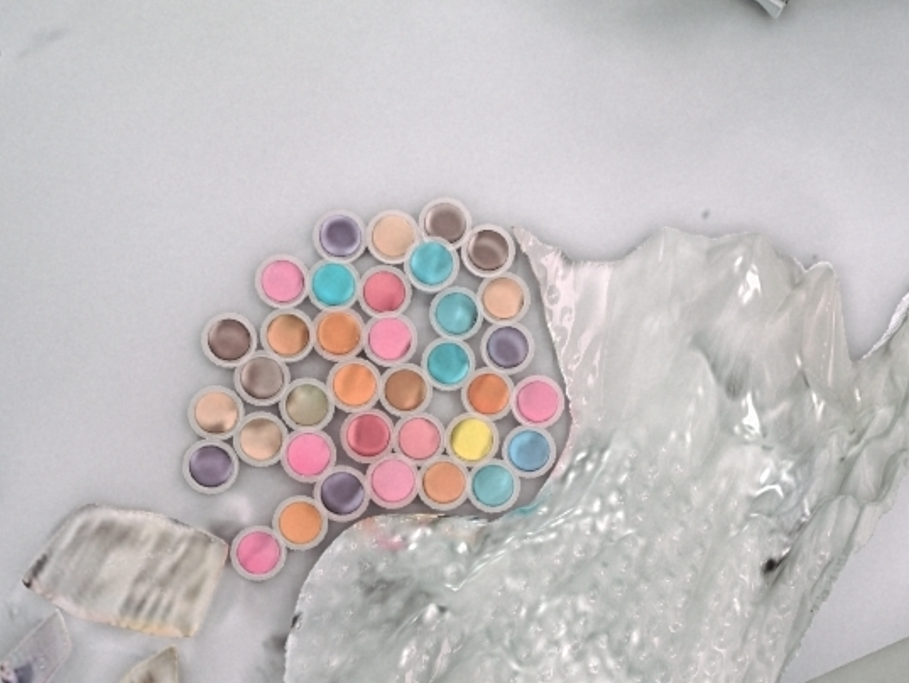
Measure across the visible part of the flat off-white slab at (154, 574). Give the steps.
Real size ≈ 7.8 cm
Opposite edges: (45, 549), (214, 588)
Size in the image = √((214 - 45)² + (588 - 549)²) = 173 px
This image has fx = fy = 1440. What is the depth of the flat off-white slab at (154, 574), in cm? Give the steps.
Distance = focal length · real size / size in the image = 1440 · 7.8 / 173 = 64.9 cm
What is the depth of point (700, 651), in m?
0.627
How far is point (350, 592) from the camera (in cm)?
65.1
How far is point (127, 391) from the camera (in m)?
0.669
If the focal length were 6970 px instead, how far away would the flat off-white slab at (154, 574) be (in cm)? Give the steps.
Distance = focal length · real size / size in the image = 6970 · 7.8 / 173 = 314.3 cm
